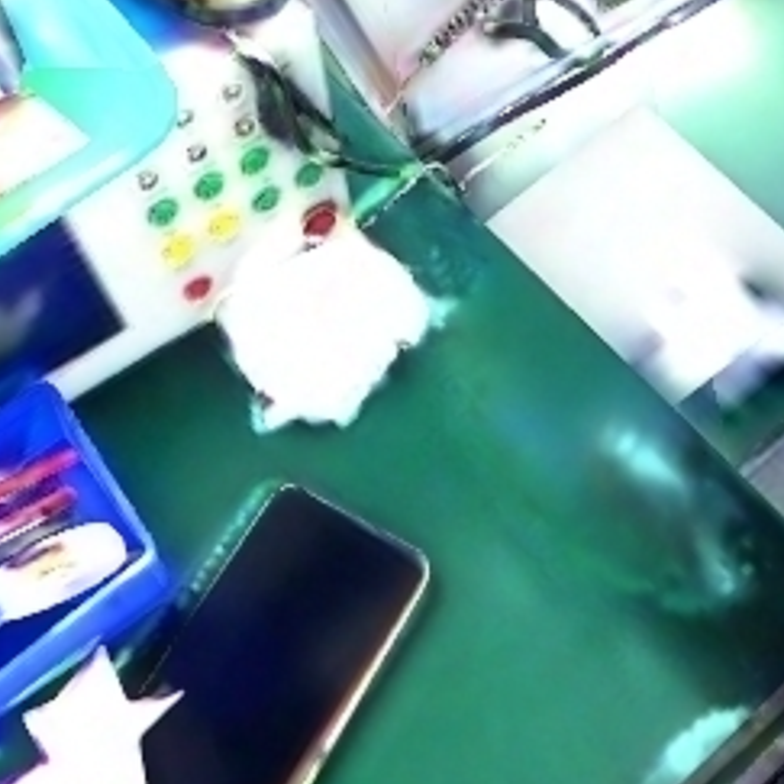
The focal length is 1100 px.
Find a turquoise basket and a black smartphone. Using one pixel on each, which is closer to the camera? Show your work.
Turquoise basket: pixel (108, 72), depth ≈ 38.0 cm
Black smartphone: pixel (262, 675), depth ≈ 44.4 cm
Comparison: 38.0 < 44.4
Closer: turquoise basket
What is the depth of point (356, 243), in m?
0.548
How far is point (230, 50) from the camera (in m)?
0.430
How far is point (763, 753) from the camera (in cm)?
41.8
